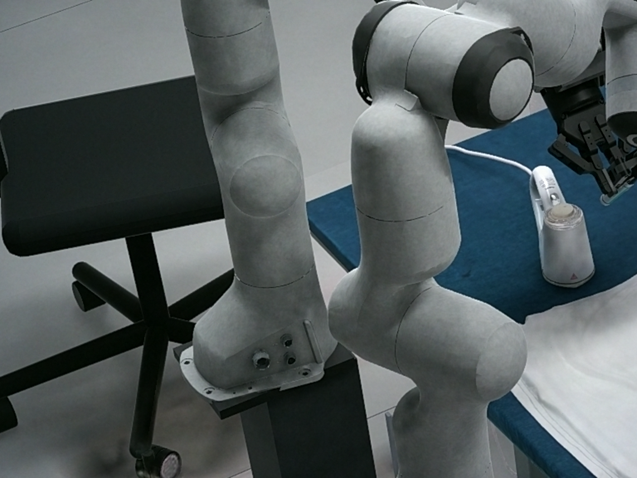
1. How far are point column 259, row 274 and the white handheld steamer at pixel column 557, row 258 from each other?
1.4 ft
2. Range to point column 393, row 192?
8.0 ft
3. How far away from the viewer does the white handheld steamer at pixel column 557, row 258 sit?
10.5 ft
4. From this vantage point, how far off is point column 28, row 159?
13.5 ft
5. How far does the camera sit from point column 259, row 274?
10.0 ft
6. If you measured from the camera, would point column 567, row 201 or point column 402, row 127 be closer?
point column 402, row 127
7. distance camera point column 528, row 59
7.9 ft
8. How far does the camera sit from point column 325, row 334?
10.3 ft
